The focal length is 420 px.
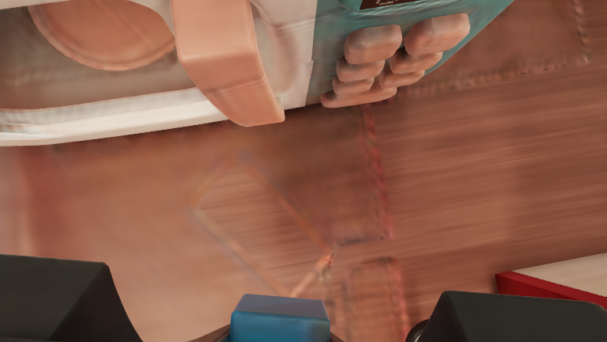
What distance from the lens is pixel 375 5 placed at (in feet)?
0.36

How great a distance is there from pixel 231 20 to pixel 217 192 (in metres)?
0.14

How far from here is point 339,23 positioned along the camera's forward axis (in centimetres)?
12.2

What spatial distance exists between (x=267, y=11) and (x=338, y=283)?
156 millimetres

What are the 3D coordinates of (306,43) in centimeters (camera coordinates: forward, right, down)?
(13.4, 0.1, -4.0)

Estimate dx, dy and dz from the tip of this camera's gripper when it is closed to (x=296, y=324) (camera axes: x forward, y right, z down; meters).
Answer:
(-0.023, 0.008, -0.012)

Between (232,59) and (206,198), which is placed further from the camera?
(206,198)

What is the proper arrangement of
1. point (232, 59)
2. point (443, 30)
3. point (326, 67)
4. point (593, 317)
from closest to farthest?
point (593, 317), point (232, 59), point (443, 30), point (326, 67)

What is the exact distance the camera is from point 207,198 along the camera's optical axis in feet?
0.73

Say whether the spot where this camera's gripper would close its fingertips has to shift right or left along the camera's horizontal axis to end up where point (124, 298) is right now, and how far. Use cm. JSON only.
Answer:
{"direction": "left", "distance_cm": 8.2}

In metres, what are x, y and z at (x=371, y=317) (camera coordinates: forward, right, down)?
(0.223, 0.036, 0.077)

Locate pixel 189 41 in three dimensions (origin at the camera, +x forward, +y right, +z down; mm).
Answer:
(99, -27, -30)

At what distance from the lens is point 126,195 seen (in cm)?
22.2

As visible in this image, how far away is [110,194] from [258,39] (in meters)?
0.13

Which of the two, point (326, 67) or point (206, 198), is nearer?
point (326, 67)

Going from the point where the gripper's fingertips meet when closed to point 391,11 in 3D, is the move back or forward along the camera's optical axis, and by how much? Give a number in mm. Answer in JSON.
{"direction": "back", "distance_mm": 37}

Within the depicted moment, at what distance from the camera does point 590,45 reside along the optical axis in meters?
0.24

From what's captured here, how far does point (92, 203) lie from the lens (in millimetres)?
221

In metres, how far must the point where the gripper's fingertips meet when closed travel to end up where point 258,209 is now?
0.08

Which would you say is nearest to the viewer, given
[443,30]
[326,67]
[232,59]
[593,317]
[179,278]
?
[593,317]

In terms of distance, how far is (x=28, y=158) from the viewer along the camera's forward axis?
221 millimetres

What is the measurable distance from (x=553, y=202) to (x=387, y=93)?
11.6cm

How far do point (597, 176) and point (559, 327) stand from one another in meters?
0.23

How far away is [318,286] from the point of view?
0.22 m

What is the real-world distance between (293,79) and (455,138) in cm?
10.9

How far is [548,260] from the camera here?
0.754ft
